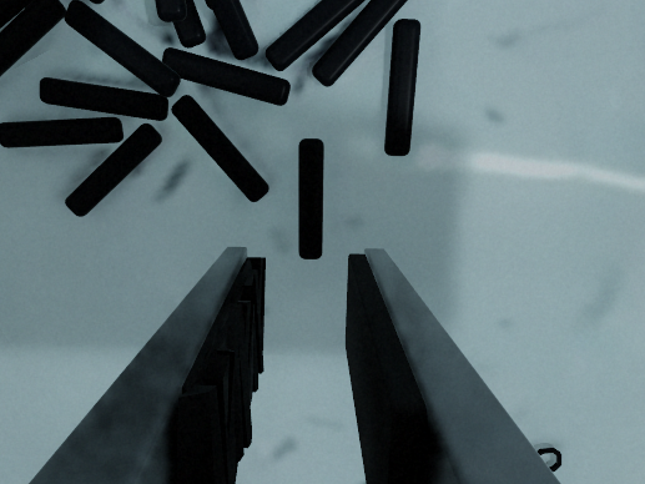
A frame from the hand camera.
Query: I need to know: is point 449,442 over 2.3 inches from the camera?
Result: no
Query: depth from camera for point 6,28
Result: 3.4 inches
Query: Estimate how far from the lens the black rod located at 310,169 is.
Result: 3.7 inches
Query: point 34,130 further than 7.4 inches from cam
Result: no
